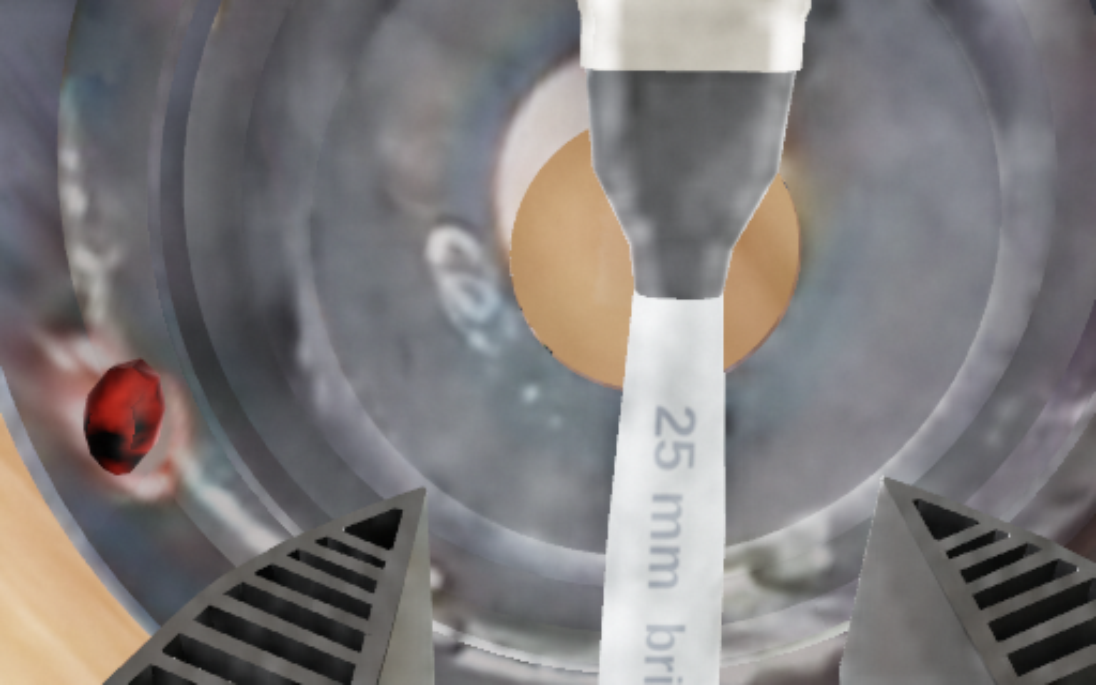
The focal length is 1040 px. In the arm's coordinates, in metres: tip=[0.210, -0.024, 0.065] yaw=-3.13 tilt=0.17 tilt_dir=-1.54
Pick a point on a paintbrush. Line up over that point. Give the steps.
Paintbrush: at (728, 63)
Where the gripper would land: (627, 491)
Error right in the picture ≈ 0.009 m
Error up in the picture ≈ 0.046 m
Picture right, in the arm's axes = (cos(yaw), sin(yaw)) = (cos(-3.13), sin(-3.13)) = (-1.000, -0.012)
Picture up, in the arm's axes = (-sin(yaw), cos(yaw)) = (0.012, -1.000)
Move = error right × picture right + error up × picture up = 0.009 × (-1.000, -0.012) + 0.046 × (0.012, -1.000) = (-0.008, -0.046) m
New position = tip + move = (0.210, -0.024) + (-0.008, -0.046) = (0.202, -0.070) m
Distance to move = √((-0.008)² + (-0.046)²) = 0.047 m
Lined up before the move (within 0.02 m)? 0.047 ≥ 0.02, so no
